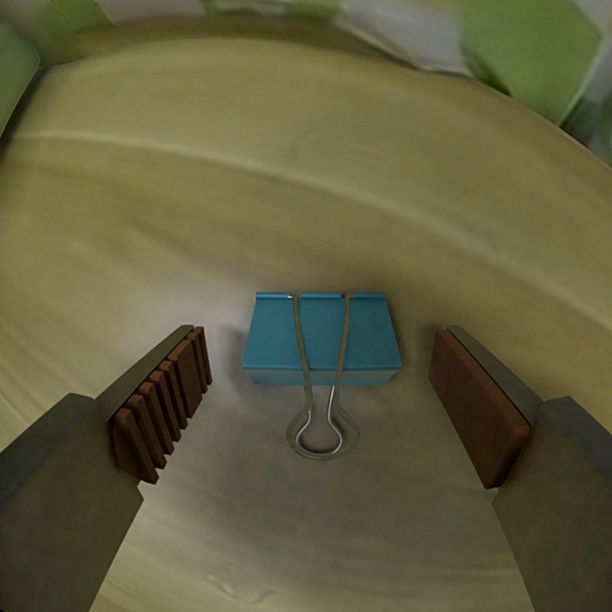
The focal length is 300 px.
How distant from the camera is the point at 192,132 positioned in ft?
0.346

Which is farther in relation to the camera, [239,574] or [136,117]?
[136,117]

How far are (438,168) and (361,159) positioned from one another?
0.030 m

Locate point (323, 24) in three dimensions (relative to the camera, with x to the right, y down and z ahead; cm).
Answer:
(0.8, -13.2, 9.8)

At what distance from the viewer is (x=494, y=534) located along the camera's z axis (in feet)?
0.261

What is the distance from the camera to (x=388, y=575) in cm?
8.0

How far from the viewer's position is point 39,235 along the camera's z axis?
103 mm

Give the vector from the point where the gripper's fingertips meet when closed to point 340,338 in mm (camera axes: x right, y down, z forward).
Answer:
(6, -4, 5)

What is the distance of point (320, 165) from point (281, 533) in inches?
5.17

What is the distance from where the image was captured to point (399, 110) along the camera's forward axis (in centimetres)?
10.4

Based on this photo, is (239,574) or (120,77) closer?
(239,574)

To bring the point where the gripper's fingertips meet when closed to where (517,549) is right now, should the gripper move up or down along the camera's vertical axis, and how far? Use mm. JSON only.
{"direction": "down", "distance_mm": 25}

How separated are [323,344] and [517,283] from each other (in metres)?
0.078

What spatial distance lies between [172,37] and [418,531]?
27.3cm

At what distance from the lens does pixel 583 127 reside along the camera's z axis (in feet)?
0.327

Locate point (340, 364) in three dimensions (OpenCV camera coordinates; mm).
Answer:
(8, 14, 70)

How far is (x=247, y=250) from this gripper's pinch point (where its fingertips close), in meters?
0.045

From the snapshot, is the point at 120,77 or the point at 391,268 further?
the point at 120,77

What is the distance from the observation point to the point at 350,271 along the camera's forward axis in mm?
95

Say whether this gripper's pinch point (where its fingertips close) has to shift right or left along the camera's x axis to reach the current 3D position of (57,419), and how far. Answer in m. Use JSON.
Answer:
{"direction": "left", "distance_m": 0.037}

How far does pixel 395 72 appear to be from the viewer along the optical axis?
0.108 meters

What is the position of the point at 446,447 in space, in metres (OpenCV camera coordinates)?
(0.047, 0.048, 0.086)

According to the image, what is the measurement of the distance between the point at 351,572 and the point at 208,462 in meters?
0.069

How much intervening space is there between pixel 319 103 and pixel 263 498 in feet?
0.494

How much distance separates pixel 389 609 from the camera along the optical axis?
0.250 feet
